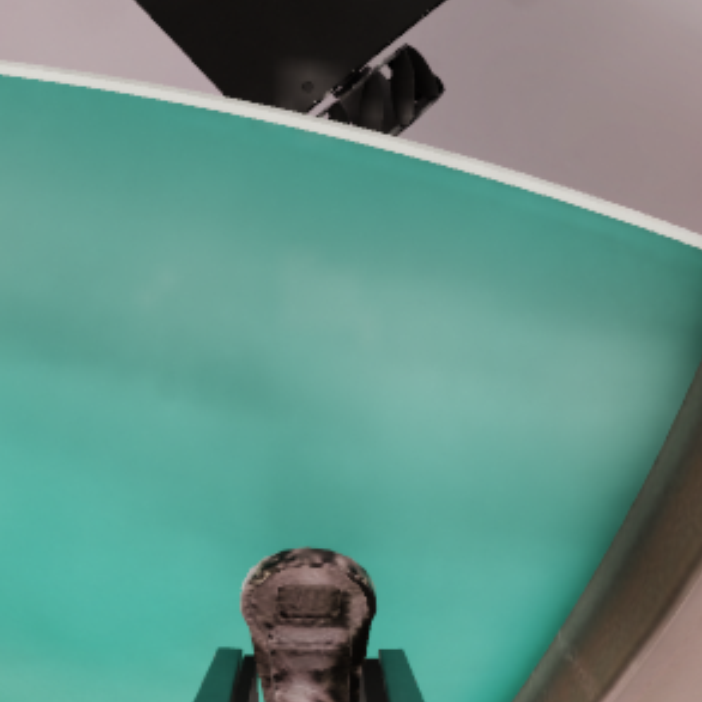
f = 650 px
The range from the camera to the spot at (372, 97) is 63 centimetres.
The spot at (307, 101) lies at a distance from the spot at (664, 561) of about 50 centimetres.
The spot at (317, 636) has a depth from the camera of 9 centimetres.
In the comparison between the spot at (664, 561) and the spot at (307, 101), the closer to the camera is the spot at (664, 561).
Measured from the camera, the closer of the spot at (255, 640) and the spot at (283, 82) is the spot at (255, 640).
